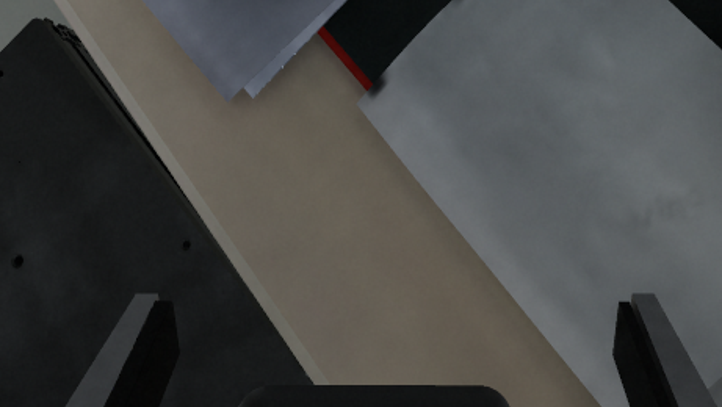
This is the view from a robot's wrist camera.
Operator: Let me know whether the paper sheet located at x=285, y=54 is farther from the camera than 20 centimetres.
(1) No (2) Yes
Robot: (2) Yes
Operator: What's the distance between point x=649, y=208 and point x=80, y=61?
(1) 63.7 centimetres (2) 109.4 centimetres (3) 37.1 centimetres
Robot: (1) 63.7 centimetres
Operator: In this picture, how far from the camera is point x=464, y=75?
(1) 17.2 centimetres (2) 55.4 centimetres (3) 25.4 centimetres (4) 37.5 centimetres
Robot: (3) 25.4 centimetres
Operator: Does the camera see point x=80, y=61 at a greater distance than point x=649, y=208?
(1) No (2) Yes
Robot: (2) Yes
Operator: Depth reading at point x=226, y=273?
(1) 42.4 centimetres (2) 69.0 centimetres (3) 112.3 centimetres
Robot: (2) 69.0 centimetres
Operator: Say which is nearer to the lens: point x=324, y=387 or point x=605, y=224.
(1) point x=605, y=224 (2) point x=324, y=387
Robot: (2) point x=324, y=387
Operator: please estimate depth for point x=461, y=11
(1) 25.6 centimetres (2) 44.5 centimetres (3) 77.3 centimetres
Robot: (1) 25.6 centimetres
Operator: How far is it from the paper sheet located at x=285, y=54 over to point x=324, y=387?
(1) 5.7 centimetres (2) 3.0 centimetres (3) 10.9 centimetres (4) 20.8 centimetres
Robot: (4) 20.8 centimetres
